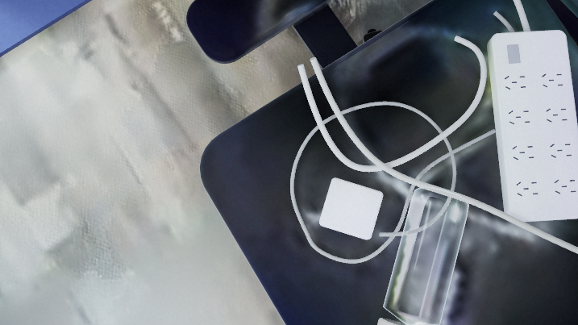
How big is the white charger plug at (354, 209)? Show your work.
Real size: about 6.1 cm
Opposite edges: (325, 200), (377, 216)
Size in the image = sqrt((377 - 325)^2 + (216 - 200)^2) = 54 px
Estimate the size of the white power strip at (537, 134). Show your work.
Real size: about 21.9 cm
Opposite edges: (527, 31), (547, 220)
Size in the image = sqrt((547 - 527)^2 + (220 - 31)^2) = 190 px
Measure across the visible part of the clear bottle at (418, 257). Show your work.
Real size: about 6.3 cm
Opposite edges: (397, 252), (454, 266)
Size in the image = sqrt((454 - 397)^2 + (266 - 252)^2) = 59 px
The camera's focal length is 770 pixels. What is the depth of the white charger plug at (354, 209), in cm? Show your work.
Distance = focal length * real size / size in the image = 770 * 6.1 / 54 = 87.0 cm
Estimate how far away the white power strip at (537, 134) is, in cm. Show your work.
Distance = focal length * real size / size in the image = 770 * 21.9 / 190 = 88.8 cm
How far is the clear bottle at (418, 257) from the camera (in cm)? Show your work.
Distance = focal length * real size / size in the image = 770 * 6.3 / 59 = 82.2 cm
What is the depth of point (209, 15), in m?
0.852
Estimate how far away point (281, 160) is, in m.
0.896
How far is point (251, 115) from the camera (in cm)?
91.3
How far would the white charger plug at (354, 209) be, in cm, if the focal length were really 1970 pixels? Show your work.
Distance = focal length * real size / size in the image = 1970 * 6.1 / 54 = 222.5 cm
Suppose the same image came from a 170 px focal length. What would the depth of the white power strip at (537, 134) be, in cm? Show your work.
Distance = focal length * real size / size in the image = 170 * 21.9 / 190 = 19.6 cm
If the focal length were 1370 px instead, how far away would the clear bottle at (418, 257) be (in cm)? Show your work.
Distance = focal length * real size / size in the image = 1370 * 6.3 / 59 = 146.3 cm
